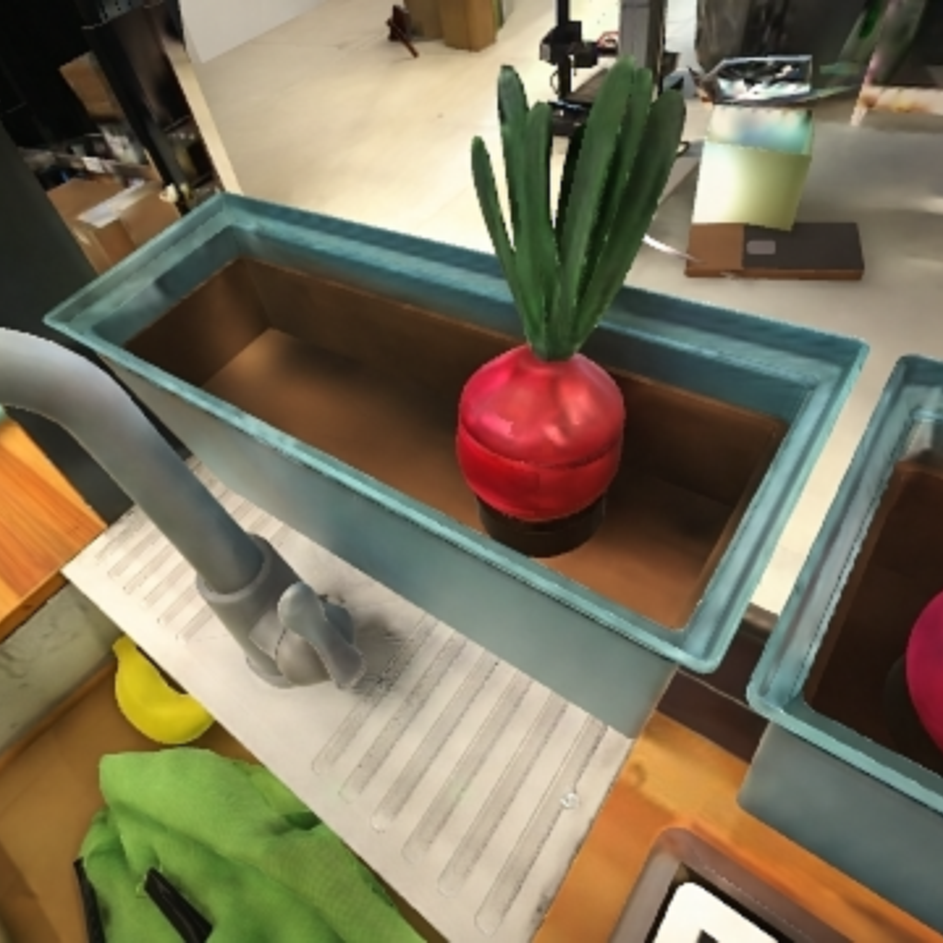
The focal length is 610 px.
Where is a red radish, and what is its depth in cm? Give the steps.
Location: (533, 457)
Edge pixels: (504, 513), (579, 126)
Span in the image = √((579 - 504)² + (513 - 126)²) = 394 px
Actual span ≈ 10.0 cm
Distance = focal length × actual span / span in the image = 610 × 10.0 / 394 = 15.5 cm
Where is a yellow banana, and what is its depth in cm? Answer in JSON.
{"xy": [132, 679], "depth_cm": 39.2}
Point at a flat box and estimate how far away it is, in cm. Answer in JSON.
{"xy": [844, 263], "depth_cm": 125.6}
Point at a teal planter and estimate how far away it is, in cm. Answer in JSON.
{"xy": [250, 331], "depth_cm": 30.3}
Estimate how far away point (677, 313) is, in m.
0.174
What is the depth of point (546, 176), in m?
0.137
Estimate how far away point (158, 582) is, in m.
0.355
